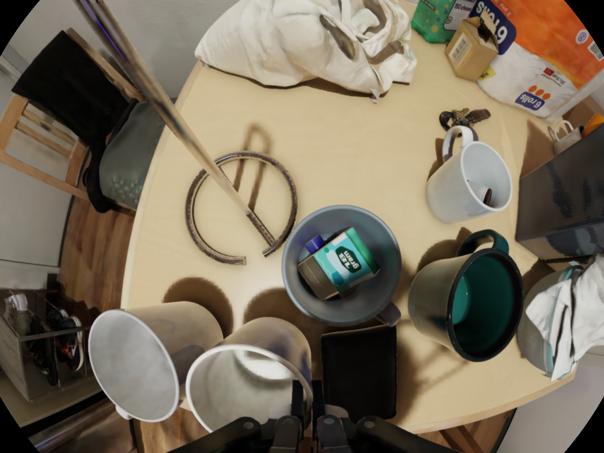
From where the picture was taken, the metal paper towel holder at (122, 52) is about 4.5 cm away.
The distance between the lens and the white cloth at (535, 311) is 17.7 cm.
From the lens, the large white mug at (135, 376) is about 15.0 cm away.
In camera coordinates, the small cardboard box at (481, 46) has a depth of 22.6 cm.
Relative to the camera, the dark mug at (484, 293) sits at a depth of 20.8 cm.
